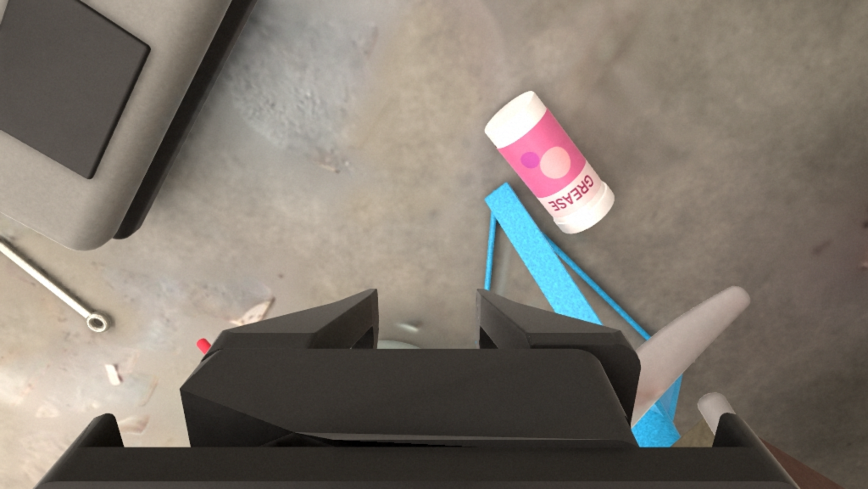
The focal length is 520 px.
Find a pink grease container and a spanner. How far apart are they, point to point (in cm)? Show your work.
Pink grease container: at (553, 179), depth ≈ 77.7 cm
Spanner: at (10, 254), depth ≈ 92.9 cm
Offset across the image ≈ 93.6 cm
Depth offset = 92.9 − 77.7 = 15.2 cm
Distance = √(offset across the image² + depth offset²) = √(93.6² + 15.2²) = 94.8 cm
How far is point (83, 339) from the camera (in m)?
1.022
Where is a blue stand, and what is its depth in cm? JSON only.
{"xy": [521, 237], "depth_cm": 83.2}
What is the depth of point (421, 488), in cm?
6.7
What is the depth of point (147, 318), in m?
1.001
